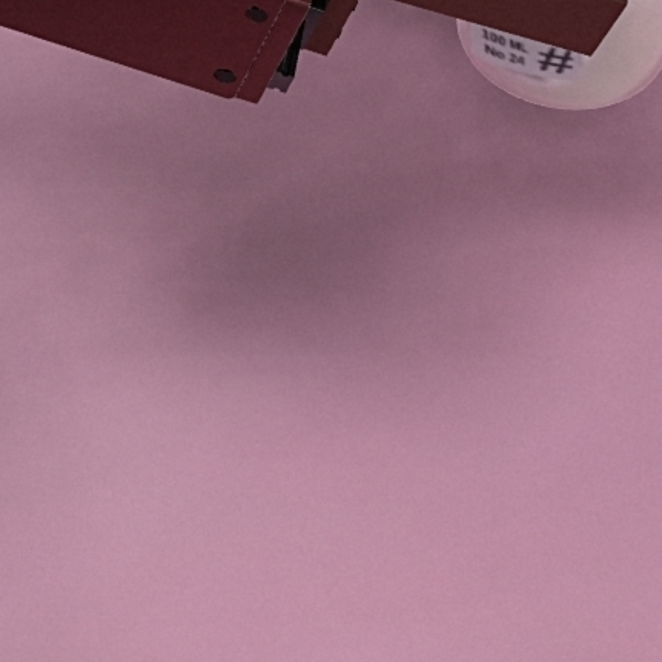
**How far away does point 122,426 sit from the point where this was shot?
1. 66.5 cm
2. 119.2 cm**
1

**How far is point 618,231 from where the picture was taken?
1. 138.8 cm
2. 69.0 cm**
2

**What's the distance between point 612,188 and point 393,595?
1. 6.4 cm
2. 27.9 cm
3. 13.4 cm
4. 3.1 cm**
3

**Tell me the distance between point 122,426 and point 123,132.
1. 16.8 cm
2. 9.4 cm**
2

